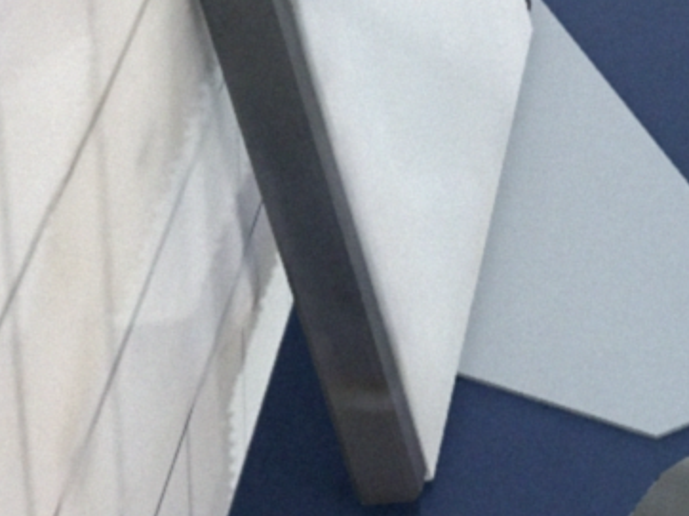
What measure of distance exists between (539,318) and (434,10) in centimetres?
13.7

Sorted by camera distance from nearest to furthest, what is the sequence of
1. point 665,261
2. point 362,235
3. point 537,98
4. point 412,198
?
1. point 362,235
2. point 412,198
3. point 665,261
4. point 537,98

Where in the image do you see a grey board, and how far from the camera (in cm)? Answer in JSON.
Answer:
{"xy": [581, 244], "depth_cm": 126.3}

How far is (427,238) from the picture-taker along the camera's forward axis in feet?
3.819

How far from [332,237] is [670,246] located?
0.259 m

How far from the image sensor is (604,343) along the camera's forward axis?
1205mm

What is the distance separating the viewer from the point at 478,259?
49.04 inches

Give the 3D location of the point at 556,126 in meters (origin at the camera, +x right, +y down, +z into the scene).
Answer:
(0.098, -0.061, 1.340)

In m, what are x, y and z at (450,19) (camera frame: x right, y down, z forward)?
(0.045, -0.102, 1.243)

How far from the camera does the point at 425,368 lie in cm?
113.9

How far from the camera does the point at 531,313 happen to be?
1.223 m

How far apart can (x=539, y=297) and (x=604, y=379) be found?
6.1 centimetres

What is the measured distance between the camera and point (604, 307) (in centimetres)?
122.6

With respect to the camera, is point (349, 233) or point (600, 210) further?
point (600, 210)

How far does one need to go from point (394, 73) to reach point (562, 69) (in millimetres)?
252

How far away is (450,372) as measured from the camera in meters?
1.176

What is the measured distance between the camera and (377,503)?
1.119 metres

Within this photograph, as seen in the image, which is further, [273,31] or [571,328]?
[571,328]
